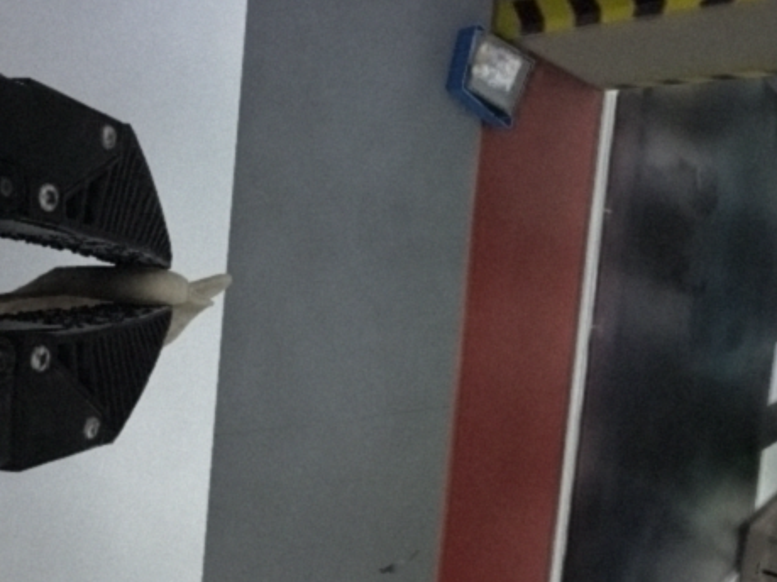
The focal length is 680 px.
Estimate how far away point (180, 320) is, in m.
0.227
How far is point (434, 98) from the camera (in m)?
2.013
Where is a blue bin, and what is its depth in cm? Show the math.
Pixel: (478, 70)
Opposite edges: (451, 62), (524, 88)
Span in pixels = √((524 - 451)² + (88 - 62)²) = 77 px
Physical span ≈ 24.4 cm
Depth = focal length × physical span / span in pixels = 680 × 24.4 / 77 = 215.5 cm
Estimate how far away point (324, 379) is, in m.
1.798
